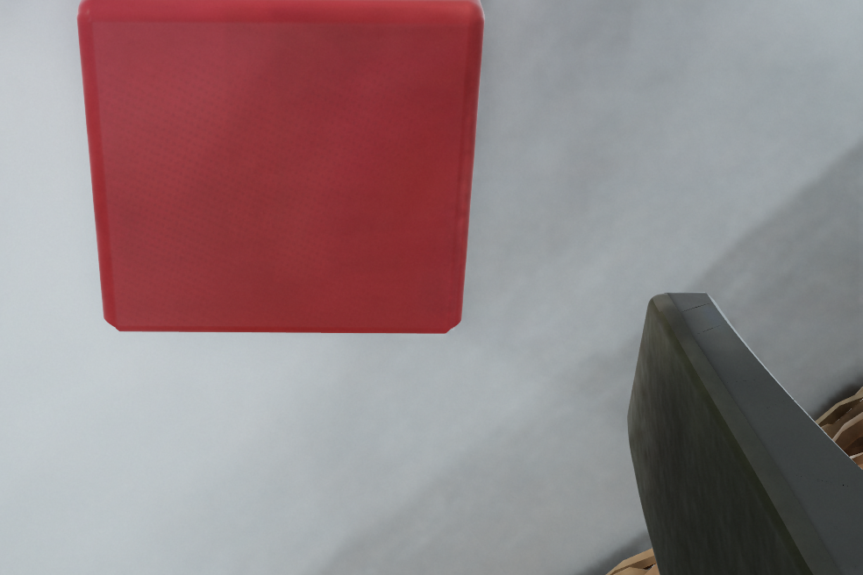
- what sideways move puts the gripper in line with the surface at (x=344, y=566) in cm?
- Right: 1.2 cm.
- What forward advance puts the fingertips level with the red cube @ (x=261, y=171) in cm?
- 2.3 cm.
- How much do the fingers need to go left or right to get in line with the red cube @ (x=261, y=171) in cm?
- Left: 0.2 cm.
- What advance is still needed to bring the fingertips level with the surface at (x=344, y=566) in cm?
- 5.9 cm.
